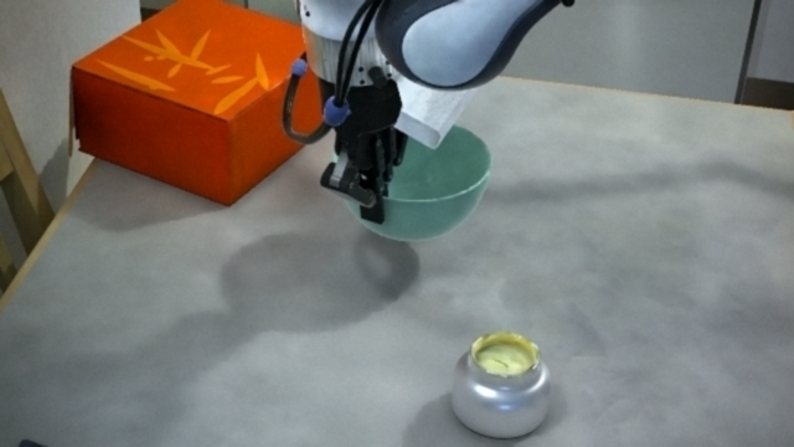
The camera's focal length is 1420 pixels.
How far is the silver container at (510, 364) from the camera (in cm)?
118.6
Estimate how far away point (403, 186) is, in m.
1.416
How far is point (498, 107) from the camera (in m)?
1.643
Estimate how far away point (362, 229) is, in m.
1.429
